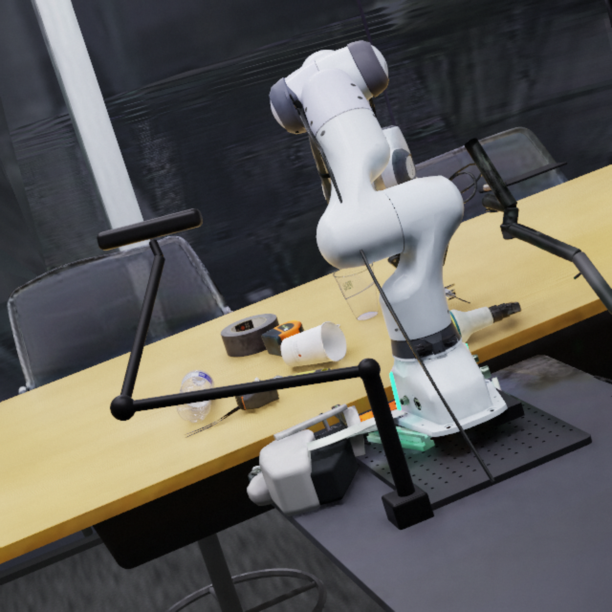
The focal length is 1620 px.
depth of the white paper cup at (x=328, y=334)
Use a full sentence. The white paper cup at (x=328, y=334) appears at a camera distance of 10.8 ft.
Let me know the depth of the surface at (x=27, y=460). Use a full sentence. In camera coordinates, the surface at (x=27, y=460) has a depth of 10.7 ft.
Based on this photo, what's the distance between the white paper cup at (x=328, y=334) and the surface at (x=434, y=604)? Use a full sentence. Measured in 3D, the distance from the white paper cup at (x=328, y=334) to the surface at (x=434, y=604) is 3.7 ft.
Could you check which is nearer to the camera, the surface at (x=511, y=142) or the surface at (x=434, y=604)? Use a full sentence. Between the surface at (x=511, y=142) and the surface at (x=434, y=604), the one closer to the camera is the surface at (x=434, y=604).
